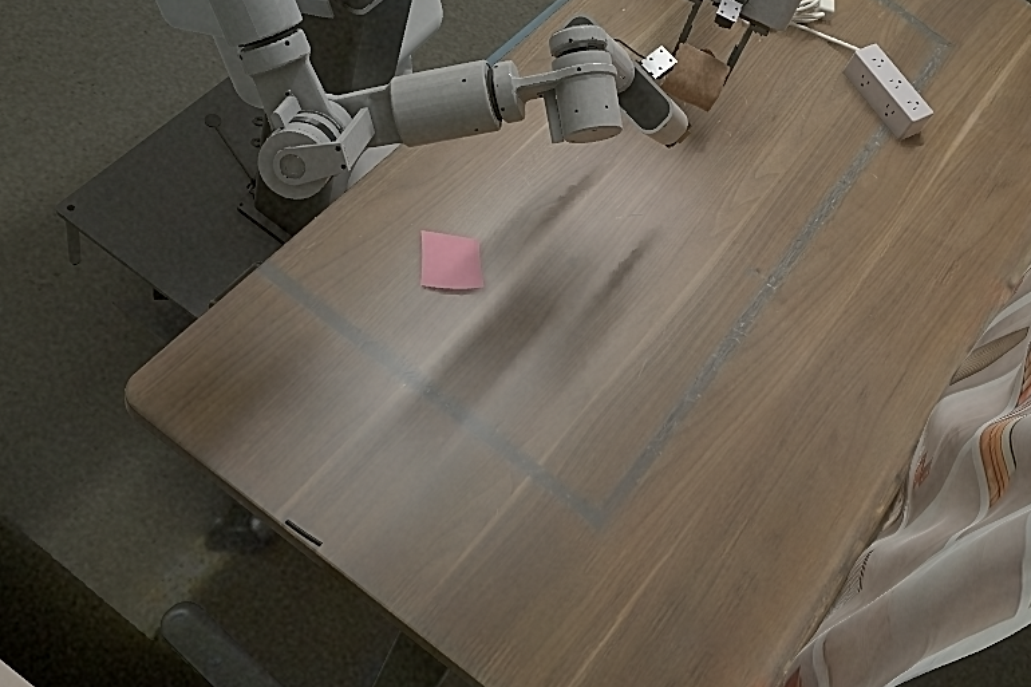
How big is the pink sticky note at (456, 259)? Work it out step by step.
True size ≈ 7.0 cm
Edges: (422, 259), (480, 260)
Size in the image = √((480 - 422)² + (260 - 259)²) = 58 px
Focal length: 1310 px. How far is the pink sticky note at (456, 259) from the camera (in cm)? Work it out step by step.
Distance from the camera = focal length · true size / size in the image = 1310 · 7.0 / 58 = 158.1 cm
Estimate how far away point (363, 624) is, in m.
2.187
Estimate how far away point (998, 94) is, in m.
2.030
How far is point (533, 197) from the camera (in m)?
1.654
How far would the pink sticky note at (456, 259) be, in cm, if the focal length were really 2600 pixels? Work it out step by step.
Distance from the camera = focal length · true size / size in the image = 2600 · 7.0 / 58 = 313.8 cm
